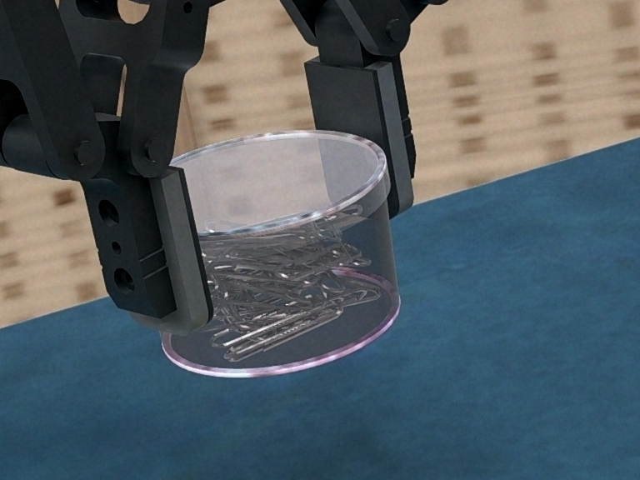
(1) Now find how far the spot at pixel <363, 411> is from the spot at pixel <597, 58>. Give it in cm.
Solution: 73.0 cm
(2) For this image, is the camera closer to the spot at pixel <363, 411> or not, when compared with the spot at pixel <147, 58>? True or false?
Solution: false
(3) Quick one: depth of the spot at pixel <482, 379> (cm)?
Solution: 61.2 cm
